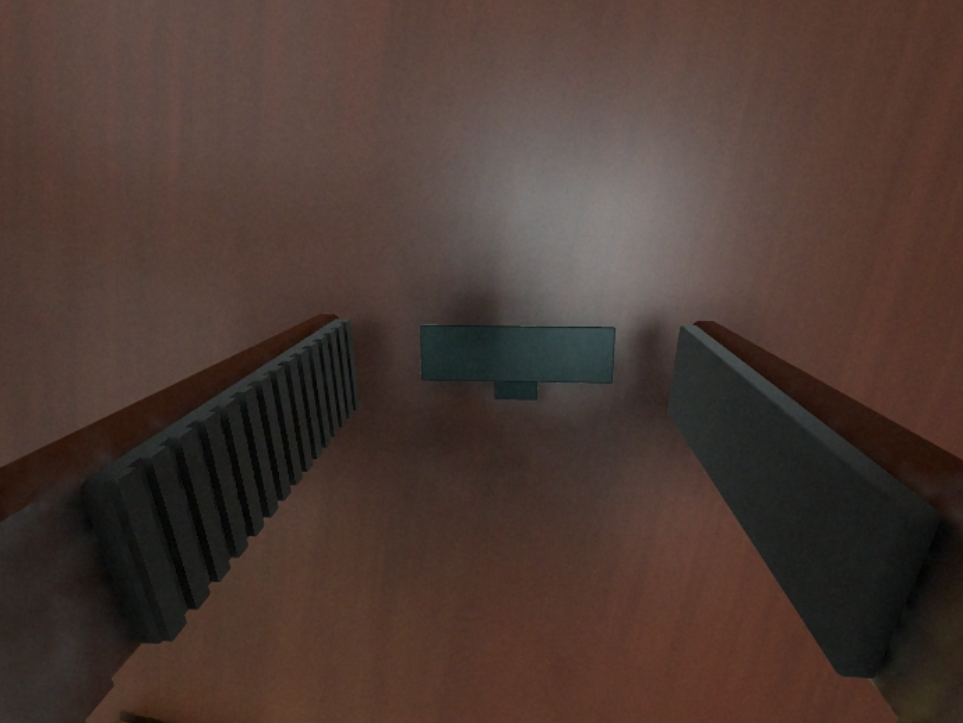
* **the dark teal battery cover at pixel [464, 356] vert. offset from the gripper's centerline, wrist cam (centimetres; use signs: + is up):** -0.7
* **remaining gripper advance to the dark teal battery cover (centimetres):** 1.7
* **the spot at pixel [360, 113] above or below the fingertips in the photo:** above
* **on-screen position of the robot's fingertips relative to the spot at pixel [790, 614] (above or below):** above
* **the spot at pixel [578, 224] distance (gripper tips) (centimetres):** 4.1
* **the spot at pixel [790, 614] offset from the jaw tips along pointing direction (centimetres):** 0.6
